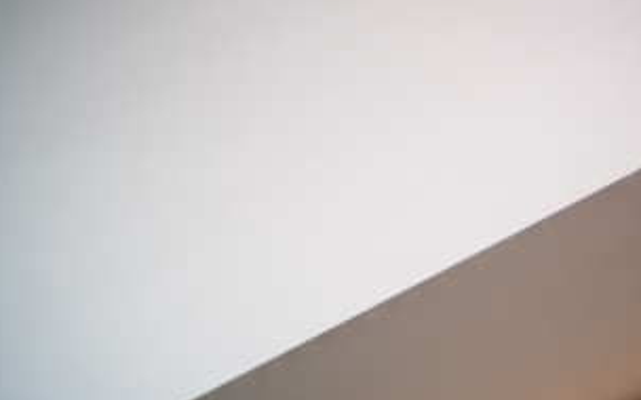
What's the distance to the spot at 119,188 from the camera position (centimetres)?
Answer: Around 52.4cm.
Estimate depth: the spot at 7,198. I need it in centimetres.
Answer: It's roughly 52.3cm from the lens.
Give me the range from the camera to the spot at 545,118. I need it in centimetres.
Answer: The spot at 545,118 sits about 52.9cm away.
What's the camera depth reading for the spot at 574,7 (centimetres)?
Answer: It's roughly 53.1cm from the lens.
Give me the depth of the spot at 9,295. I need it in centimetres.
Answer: I'd estimate 52.1cm.
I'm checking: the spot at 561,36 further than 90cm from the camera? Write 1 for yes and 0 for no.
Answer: 0
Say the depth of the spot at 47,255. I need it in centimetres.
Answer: It's roughly 52.2cm from the lens.
